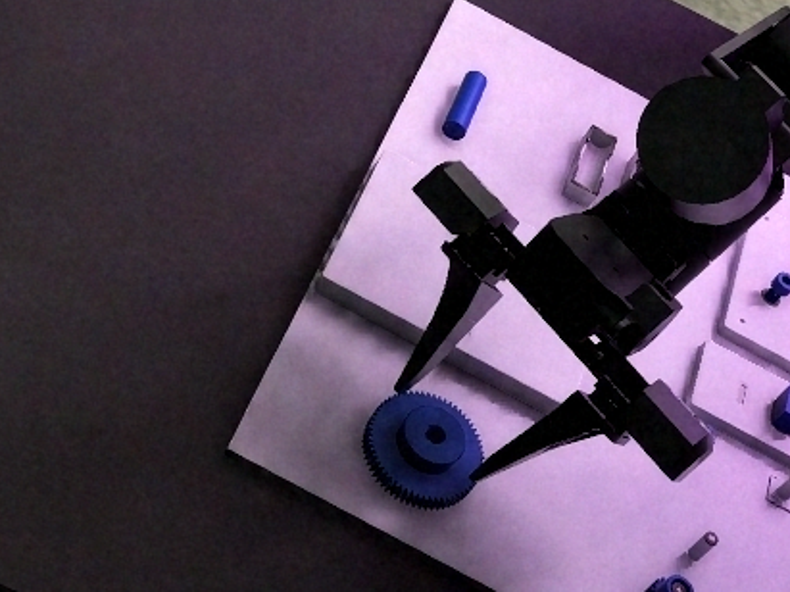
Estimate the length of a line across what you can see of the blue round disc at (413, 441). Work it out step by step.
Physical span ≈ 6.2 cm
Edge pixels: (378, 406), (466, 494)
Span in pixels = √((466 - 378)² + (494 - 406)²) = 124 px
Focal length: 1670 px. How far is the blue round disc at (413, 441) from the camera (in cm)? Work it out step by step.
Depth = focal length × physical span / span in pixels = 1670 × 6.2 / 124 = 83.5 cm
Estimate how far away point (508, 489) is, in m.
0.847
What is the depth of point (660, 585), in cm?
83.2
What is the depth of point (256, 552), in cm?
78.0
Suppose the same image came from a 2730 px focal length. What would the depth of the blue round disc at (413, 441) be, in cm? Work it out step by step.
Depth = focal length × physical span / span in pixels = 2730 × 6.2 / 124 = 136.5 cm
